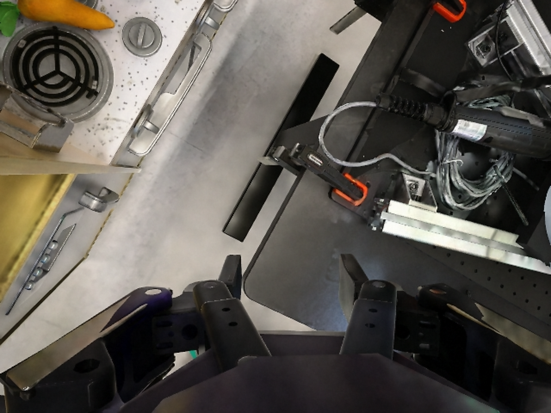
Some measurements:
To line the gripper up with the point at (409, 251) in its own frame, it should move 17.2 cm to the right and 9.4 cm down.
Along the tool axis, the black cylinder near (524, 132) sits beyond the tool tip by 32.3 cm.
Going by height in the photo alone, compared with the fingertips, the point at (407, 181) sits higher.
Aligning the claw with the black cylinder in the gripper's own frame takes 29.7 cm to the right and 6.3 cm up.
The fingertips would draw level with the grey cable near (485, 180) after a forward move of 35.1 cm.
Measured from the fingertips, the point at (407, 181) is 36.5 cm away.
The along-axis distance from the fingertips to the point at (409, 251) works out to 34.3 cm.
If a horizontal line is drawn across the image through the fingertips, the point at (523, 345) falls below it.
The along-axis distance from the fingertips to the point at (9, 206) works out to 19.6 cm.
